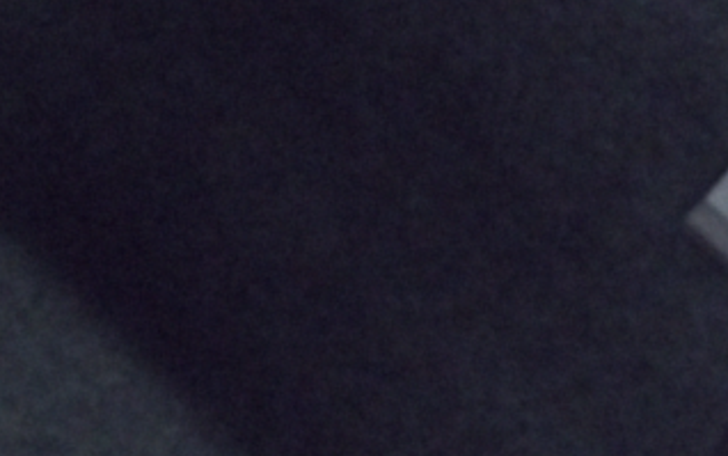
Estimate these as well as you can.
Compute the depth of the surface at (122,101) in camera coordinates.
38.9 inches
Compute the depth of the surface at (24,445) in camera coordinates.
36.3 inches
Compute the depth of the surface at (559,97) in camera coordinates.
40.6 inches
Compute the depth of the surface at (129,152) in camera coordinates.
38.6 inches
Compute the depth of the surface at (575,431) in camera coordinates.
38.4 inches
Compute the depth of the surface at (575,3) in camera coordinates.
41.4 inches
